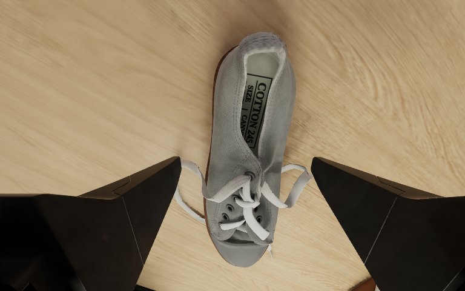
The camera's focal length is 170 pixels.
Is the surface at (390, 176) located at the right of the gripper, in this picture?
yes
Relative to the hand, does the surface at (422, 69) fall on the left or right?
Going by the photo, right.
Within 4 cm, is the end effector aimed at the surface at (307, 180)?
no
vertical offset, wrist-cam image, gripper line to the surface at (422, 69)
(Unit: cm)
It's 6.0 cm up.
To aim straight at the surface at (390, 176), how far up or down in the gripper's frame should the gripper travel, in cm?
Around 5.9 cm down, I think.
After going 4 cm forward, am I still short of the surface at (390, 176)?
yes
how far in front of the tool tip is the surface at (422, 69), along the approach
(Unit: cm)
Around 7.0 cm forward.
